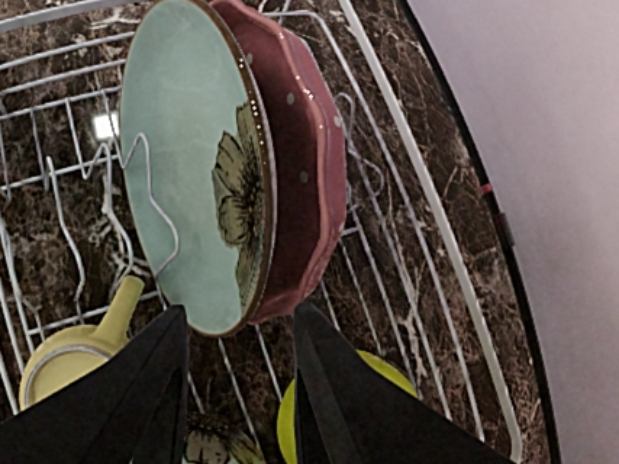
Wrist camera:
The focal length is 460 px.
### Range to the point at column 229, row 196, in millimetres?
The distance from the camera to the point at column 229, row 196 comes out to 236 millimeters.

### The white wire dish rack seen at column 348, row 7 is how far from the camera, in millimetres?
The white wire dish rack seen at column 348, row 7 is at a depth of 327 millimeters.

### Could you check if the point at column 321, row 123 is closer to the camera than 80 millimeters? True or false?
false

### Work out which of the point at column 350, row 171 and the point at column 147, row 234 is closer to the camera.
Between the point at column 147, row 234 and the point at column 350, row 171, the nearer to the camera turns out to be the point at column 147, row 234.

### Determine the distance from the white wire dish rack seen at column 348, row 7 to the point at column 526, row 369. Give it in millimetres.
In the real scene, the white wire dish rack seen at column 348, row 7 and the point at column 526, row 369 are separated by 395 millimeters, point to point.

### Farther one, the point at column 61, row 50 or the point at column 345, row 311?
Of the pair the point at column 61, row 50 and the point at column 345, row 311, the one farther out is the point at column 345, row 311.

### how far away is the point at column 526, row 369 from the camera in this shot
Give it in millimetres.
Along the camera's viewing axis, the point at column 526, row 369 is 447 millimeters out.

